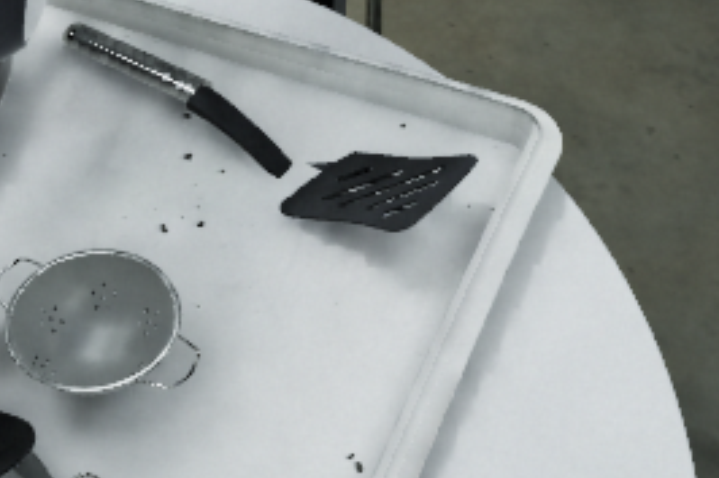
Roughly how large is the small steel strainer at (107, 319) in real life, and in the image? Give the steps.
Actual size ≈ 9.7 cm
Endpoints: (6, 328), (180, 314)
Apparent size = √((180 - 6)² + (328 - 314)²) = 175 px
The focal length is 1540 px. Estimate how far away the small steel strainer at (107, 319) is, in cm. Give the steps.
Distance = focal length × actual size / apparent size = 1540 × 9.7 / 175 = 85.4 cm
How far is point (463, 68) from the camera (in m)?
2.081
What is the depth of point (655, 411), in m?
0.847
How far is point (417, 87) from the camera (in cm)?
99.5
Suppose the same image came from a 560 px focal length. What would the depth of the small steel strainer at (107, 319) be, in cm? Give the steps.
Distance = focal length × actual size / apparent size = 560 × 9.7 / 175 = 31.0 cm
